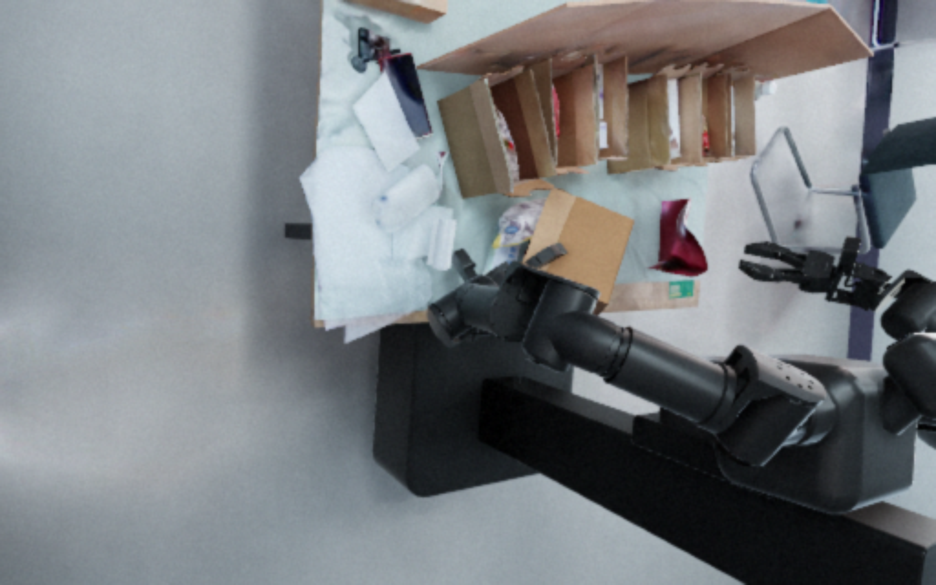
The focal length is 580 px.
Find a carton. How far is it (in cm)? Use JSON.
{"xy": [483, 167], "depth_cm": 113.6}
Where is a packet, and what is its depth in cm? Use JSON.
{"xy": [673, 216], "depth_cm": 157.9}
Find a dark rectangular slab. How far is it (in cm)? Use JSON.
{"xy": [404, 83], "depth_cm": 113.2}
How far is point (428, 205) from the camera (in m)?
1.174
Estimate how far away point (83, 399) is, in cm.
134.3
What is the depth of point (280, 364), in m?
1.596
